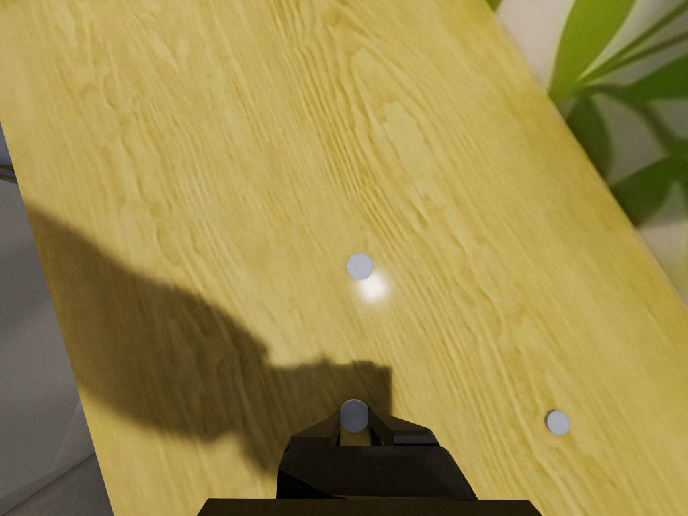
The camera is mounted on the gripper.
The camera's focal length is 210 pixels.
Operator: is the round grey disc located at [353, 411] nearer to camera compared to the spot at [361, 400]
A: No
B: Yes
Robot: B: Yes
Operator: how far apart the round grey disc located at [353, 411] and the spot at [520, 249]
A: 0.210m
B: 0.118m
Robot: A: 0.210m
Operator: Tell me the distance from the viewpoint to the spot at [99, 267].
A: 0.387m
B: 0.101m
C: 0.197m
Robot: C: 0.197m
Operator: I'd like to know the distance between the spot at [99, 267] and the spot at [679, 256].
A: 0.821m
B: 0.524m
Robot: B: 0.524m
Operator: Work out how far the spot at [520, 249] is from the camera's viewpoint.
A: 0.103m
B: 0.199m
Robot: B: 0.199m
Operator: Along the viewing direction, how far away is the spot at [679, 256]?
A: 0.109m
B: 0.067m
C: 0.178m
Robot: C: 0.178m
Operator: Please tell me the depth of the spot at [261, 321] as seen from the camera.
A: 0.191m
B: 0.296m
Robot: A: 0.191m
Operator: what depth is the spot at [662, 209] at
A: 0.121m
B: 0.174m
C: 0.250m
Robot: B: 0.174m
